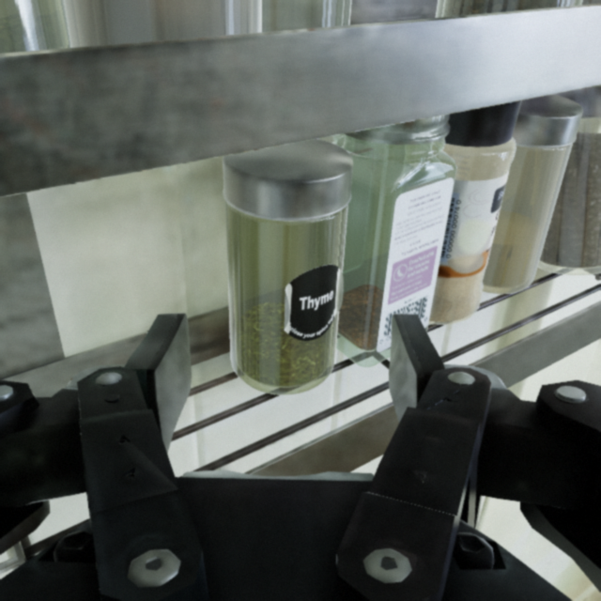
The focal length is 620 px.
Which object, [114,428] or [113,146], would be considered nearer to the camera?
[114,428]

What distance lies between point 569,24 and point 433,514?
0.532 ft

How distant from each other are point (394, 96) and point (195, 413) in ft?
0.62

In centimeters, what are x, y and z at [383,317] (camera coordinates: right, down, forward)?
(3.3, 0.7, 24.6)

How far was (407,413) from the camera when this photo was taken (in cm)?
9.7

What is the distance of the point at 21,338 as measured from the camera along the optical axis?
0.723ft

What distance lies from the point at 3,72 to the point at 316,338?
0.15m

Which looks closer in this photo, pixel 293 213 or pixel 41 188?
pixel 41 188

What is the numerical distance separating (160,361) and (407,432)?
0.06 meters

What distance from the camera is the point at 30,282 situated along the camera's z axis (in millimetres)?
212

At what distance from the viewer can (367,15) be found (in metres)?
0.24

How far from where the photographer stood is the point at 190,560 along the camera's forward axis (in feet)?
0.22

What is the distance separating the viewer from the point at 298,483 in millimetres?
92

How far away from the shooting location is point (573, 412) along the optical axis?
0.350ft

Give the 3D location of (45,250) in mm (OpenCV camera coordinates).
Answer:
(-87, -17, 212)

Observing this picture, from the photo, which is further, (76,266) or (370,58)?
(76,266)

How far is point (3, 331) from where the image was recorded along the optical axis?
215 millimetres
